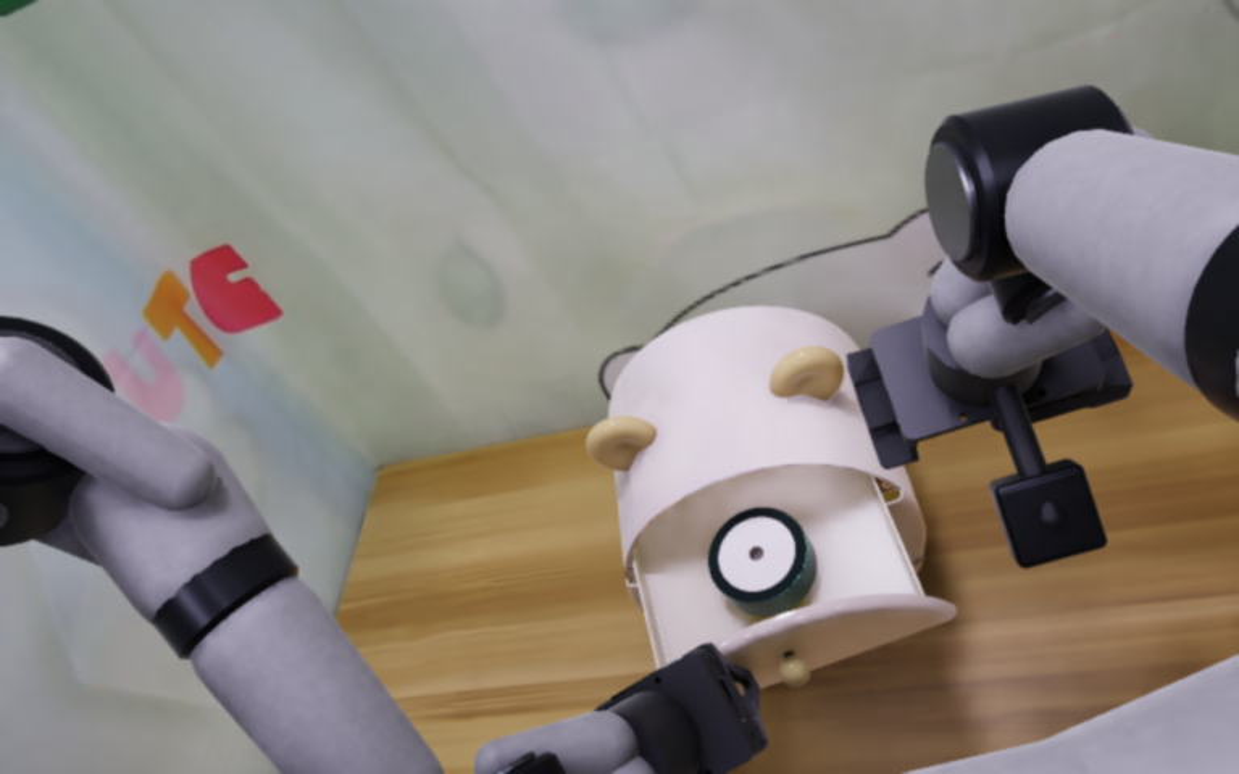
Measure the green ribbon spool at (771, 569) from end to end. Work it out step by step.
True span ≈ 7.6 cm
Edges: (724, 522), (801, 599)
Apparent span = √((801 − 724)² + (599 − 522)²) = 109 px
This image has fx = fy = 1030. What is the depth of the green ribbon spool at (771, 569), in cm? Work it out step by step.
Depth = focal length × true span / apparent span = 1030 × 7.6 / 109 = 71.8 cm
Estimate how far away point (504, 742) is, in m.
0.519
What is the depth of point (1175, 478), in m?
0.848
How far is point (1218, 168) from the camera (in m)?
0.268
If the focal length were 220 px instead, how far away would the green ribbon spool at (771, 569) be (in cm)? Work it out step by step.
Depth = focal length × true span / apparent span = 220 × 7.6 / 109 = 15.3 cm
